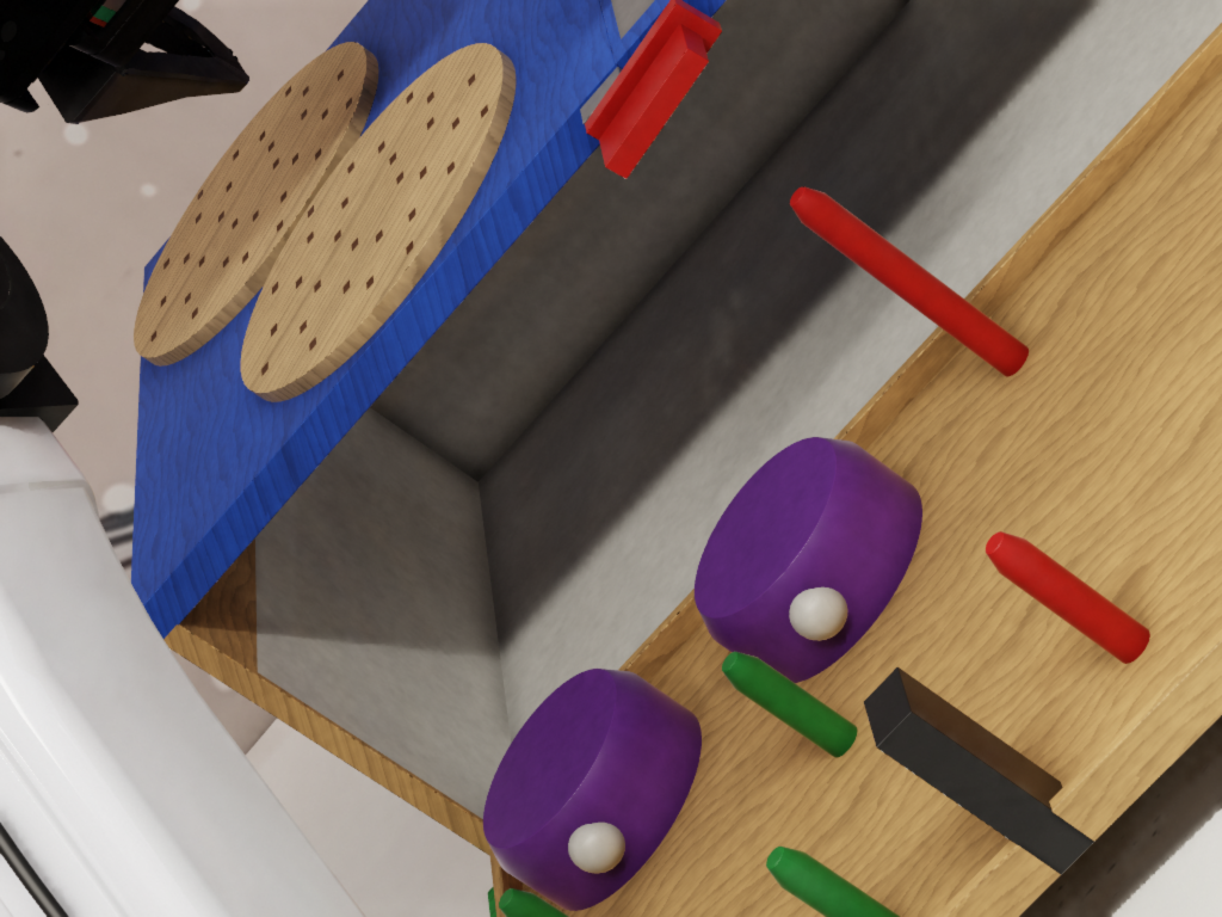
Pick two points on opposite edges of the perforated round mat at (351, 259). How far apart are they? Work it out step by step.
Real span ≈ 12.1 cm
Edge pixels: (256, 393), (500, 51)
Apparent span = √((500 − 256)² + (393 − 51)²) = 420 px
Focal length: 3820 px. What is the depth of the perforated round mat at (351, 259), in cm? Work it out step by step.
Distance from the camera = focal length × real span / apparent span = 3820 × 12.1 / 420 = 110.1 cm
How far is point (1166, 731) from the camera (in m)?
0.866
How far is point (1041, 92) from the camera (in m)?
1.146
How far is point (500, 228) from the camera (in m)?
1.041
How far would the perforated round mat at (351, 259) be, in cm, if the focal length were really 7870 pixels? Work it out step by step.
Distance from the camera = focal length × real span / apparent span = 7870 × 12.1 / 420 = 226.7 cm
